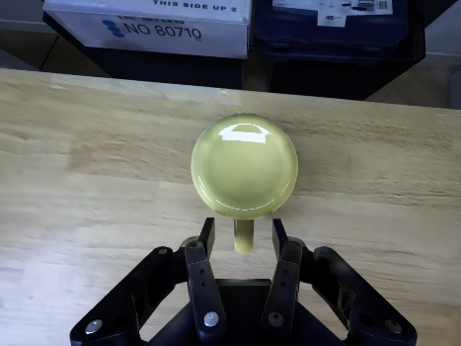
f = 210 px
### How far into the scene is the white carton seen at (195, 18), counting from the camera?
418 millimeters.

### Along the approach vector, what's the offset from the TCP to the spot at pixel (215, 242)?
39 millimeters.

### Is the spot at pixel (370, 167) less than 98 millimeters from the gripper's fingertips?
No.

